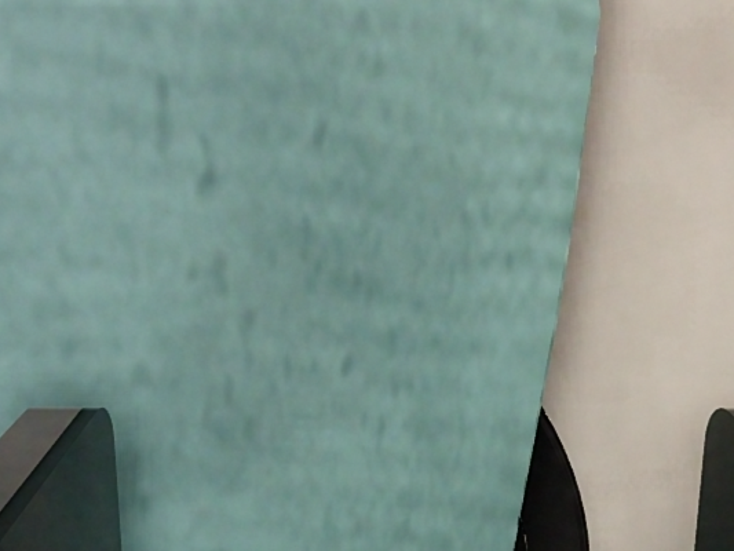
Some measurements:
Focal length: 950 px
### distance camera the surface at [378, 252]
Roughly 3.9 inches.

### distance camera the surface at [68, 150]
Roughly 3.8 inches.

### distance camera the surface at [675, 499]
Roughly 4.8 inches.

### distance camera the surface at [357, 345]
Roughly 4.0 inches.

